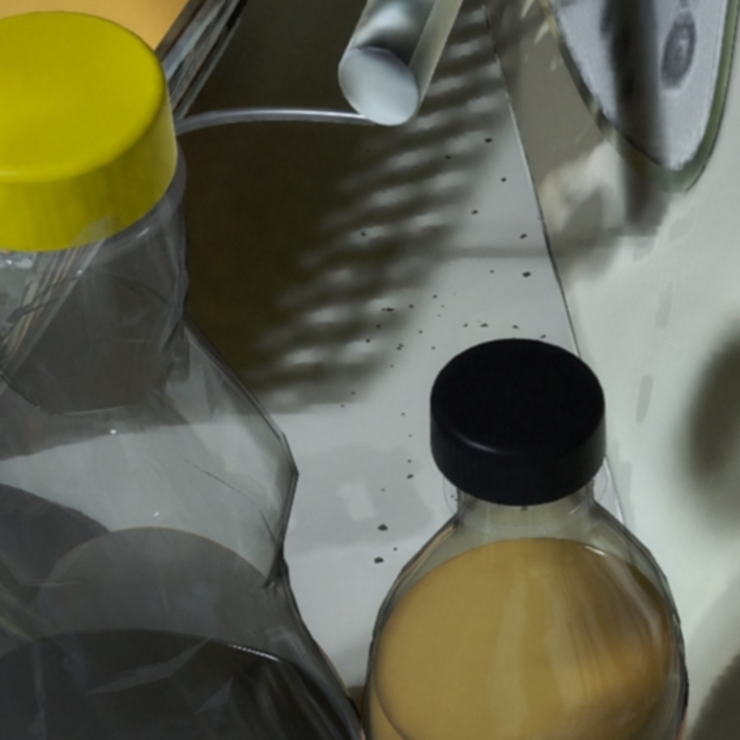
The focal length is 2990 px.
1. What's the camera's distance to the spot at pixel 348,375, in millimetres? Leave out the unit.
795
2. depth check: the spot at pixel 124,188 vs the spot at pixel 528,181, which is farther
spot at pixel 528,181
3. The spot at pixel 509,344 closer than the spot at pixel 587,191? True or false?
true
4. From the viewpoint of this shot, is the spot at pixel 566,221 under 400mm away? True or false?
false
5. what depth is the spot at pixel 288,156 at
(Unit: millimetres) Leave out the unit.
859
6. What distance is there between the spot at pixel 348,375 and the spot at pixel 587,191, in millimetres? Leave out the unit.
83
